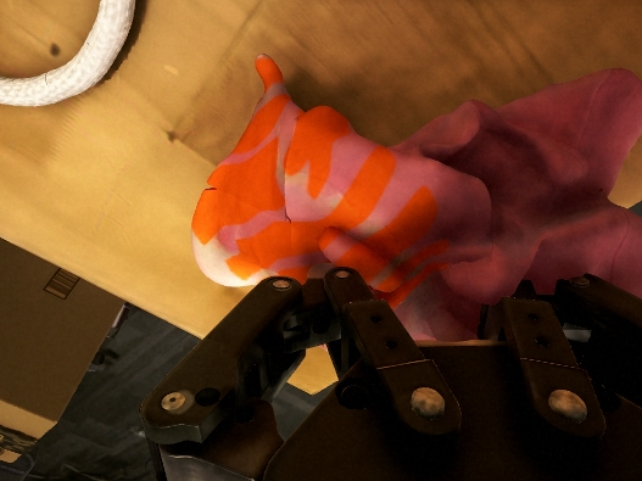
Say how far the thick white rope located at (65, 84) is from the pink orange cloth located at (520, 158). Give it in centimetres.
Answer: 20.7 centimeters
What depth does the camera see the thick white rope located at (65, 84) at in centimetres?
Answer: 19.9 centimeters
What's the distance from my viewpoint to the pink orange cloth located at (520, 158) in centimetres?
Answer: 15.1 centimeters
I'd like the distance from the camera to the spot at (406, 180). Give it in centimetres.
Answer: 13.0 centimeters
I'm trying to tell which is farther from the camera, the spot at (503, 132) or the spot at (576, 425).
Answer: the spot at (503, 132)
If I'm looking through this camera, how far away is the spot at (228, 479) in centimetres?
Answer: 7.8 centimeters
